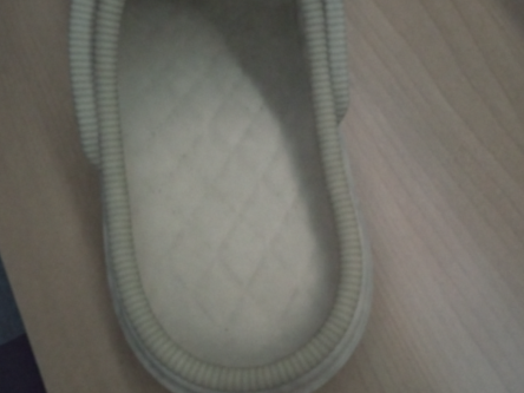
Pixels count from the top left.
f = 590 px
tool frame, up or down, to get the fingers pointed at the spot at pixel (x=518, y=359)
down
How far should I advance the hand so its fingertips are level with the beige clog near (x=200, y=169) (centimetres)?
approx. 12.1 centimetres
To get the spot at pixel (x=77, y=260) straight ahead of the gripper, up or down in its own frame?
down
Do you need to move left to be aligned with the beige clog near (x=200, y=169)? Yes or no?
yes
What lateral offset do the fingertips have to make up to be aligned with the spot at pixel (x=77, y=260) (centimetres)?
left 8.5 centimetres
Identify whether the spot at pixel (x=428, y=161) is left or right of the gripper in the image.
right
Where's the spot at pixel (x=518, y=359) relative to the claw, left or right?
right
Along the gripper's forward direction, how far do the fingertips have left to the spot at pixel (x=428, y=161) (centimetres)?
approx. 15.7 centimetres
